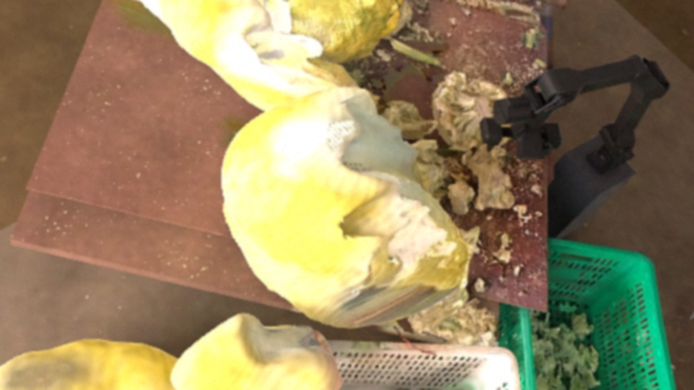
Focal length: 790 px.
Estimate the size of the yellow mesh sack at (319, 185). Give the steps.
Physical size ≈ 53.7 cm
Edges: (274, 108), (398, 319)
Size in pixels = √((398 − 274)² + (319 − 108)²) = 245 px
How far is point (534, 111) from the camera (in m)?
1.69
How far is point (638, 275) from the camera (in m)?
2.00
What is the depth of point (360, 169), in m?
1.63
